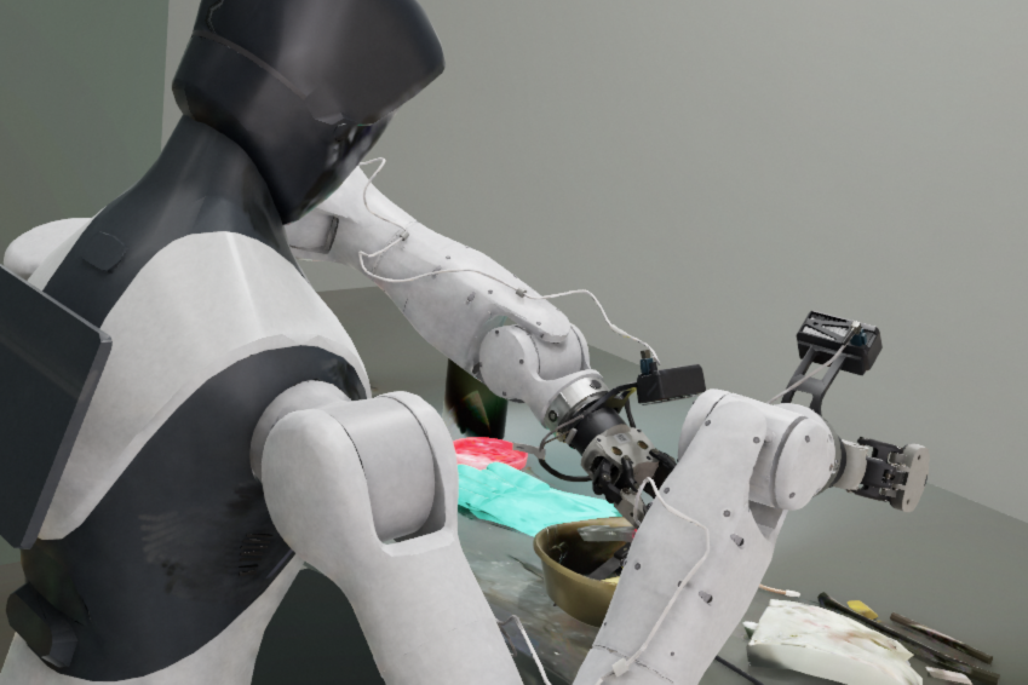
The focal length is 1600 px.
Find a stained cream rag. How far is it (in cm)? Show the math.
Location: (804, 642)
Edge pixels: (754, 630), (907, 659)
Size in pixels = sqrt((907 - 754)**2 + (659 - 630)**2) = 156 px
Physical size ~ 16.9 cm
Depth = focal length * physical size / size in pixels = 1600 * 16.9 / 156 = 173.3 cm
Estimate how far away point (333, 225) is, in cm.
172.5
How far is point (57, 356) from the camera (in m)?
1.21
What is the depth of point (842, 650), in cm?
163.9
